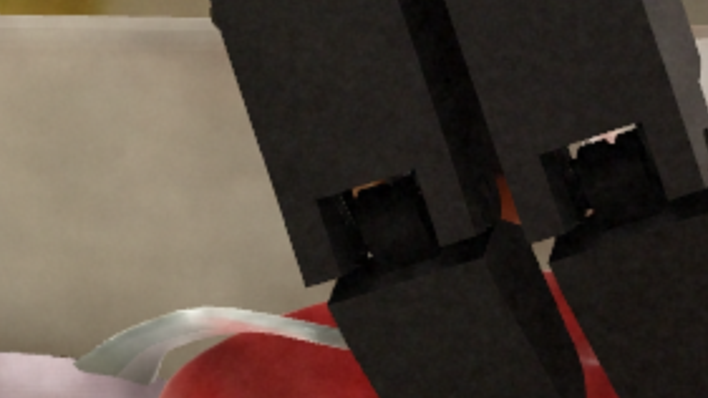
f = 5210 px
From the lens, the spot at column 291, row 210 is about 68.1 cm away.
Measured from the camera, the farther of the spot at column 575, row 253 and the spot at column 11, row 147 is the spot at column 11, row 147.
As the crow flies, the spot at column 555, row 366 to the spot at column 575, row 253 is 2.4 cm.
The Euclidean distance from the spot at column 11, row 147 to the spot at column 608, row 258 measures 19.5 cm.
